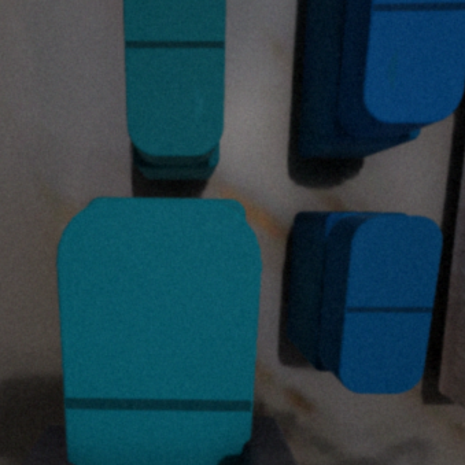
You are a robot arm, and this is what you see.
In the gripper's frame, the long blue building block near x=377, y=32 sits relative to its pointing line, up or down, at 0.10 m up.
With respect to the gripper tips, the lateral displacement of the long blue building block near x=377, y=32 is 0.06 m to the right.
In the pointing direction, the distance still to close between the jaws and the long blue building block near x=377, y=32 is 0.05 m.
